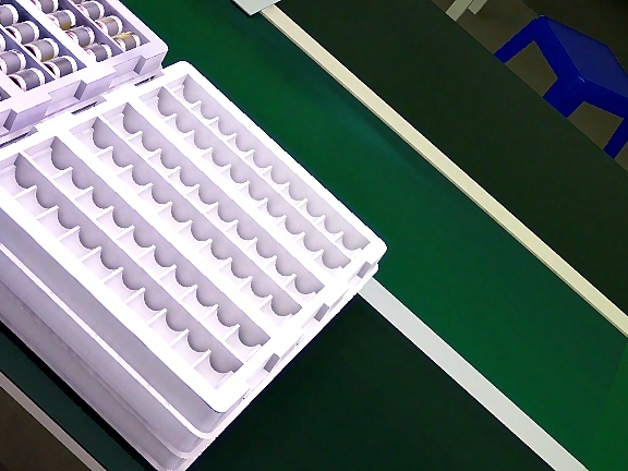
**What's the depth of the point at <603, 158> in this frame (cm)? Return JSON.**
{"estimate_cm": 184.2}

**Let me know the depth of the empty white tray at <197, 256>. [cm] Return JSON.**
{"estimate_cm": 95.8}

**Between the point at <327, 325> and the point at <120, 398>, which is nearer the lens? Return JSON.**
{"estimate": "point at <120, 398>"}

